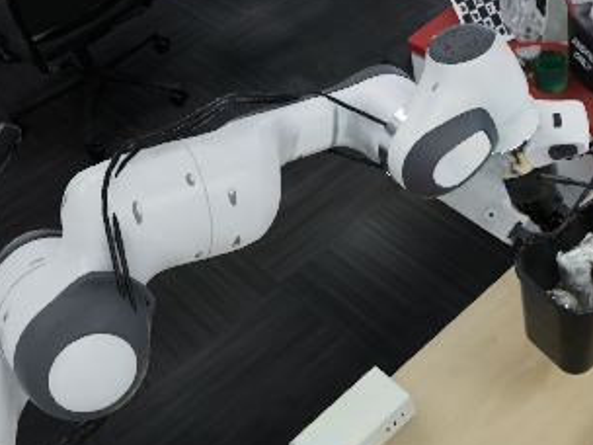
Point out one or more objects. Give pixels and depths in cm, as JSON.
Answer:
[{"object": "white box", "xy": [352, 440], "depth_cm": 119.2}]

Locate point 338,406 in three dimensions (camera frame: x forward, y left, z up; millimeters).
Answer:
(1232, -62, -267)

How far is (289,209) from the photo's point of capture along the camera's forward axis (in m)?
2.685

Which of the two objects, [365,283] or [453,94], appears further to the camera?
[365,283]

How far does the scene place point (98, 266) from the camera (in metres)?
0.706

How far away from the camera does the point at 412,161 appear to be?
0.828 metres

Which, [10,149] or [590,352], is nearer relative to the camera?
[590,352]

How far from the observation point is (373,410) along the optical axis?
3.985 ft

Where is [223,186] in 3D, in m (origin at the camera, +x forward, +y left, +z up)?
(0.732, 0.062, 0.031)

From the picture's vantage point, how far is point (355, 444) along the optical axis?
118.7cm

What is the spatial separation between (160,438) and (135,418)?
102 mm

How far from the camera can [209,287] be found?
8.338ft

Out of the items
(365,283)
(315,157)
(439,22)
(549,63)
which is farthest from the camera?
(315,157)

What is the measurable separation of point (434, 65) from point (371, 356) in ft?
5.010

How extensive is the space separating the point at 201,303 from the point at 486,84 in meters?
1.791

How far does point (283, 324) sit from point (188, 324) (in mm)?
285

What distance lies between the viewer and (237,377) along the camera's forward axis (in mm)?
2310

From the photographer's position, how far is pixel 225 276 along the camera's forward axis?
2.559 meters
